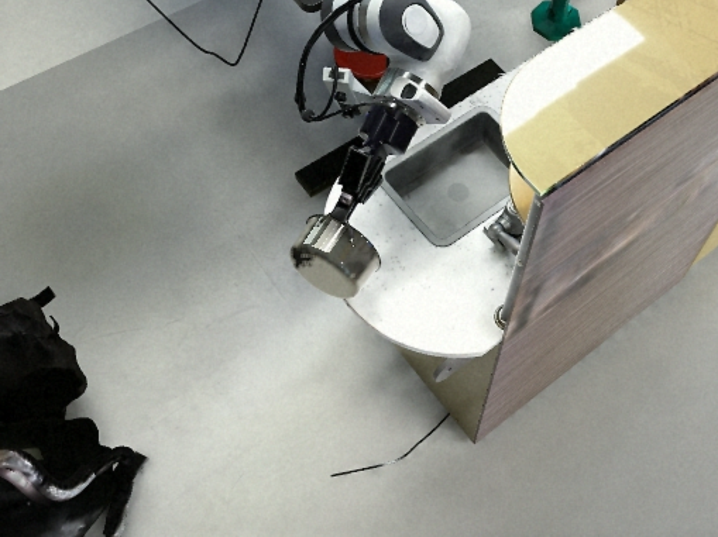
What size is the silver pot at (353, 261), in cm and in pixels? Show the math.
Real span ≈ 11.9 cm
Edge pixels: (303, 229), (365, 284)
Span in pixels = √((365 - 303)² + (284 - 229)²) = 83 px
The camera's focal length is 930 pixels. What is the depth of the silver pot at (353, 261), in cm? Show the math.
Depth = focal length × real span / span in pixels = 930 × 11.9 / 83 = 133.3 cm
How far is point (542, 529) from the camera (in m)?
1.83
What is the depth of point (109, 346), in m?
1.96
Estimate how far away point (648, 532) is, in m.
1.83
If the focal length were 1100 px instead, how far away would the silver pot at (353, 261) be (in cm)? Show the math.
Depth = focal length × real span / span in pixels = 1100 × 11.9 / 83 = 157.7 cm
